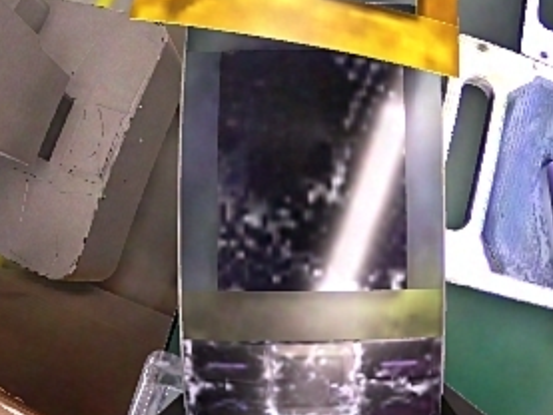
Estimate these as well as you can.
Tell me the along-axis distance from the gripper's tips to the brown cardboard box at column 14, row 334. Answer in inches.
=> 10.2 in.
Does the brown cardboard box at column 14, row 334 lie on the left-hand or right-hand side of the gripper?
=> Left.
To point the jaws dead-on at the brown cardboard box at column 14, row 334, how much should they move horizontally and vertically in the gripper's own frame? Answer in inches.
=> Left 11.6 in, down 7.2 in.
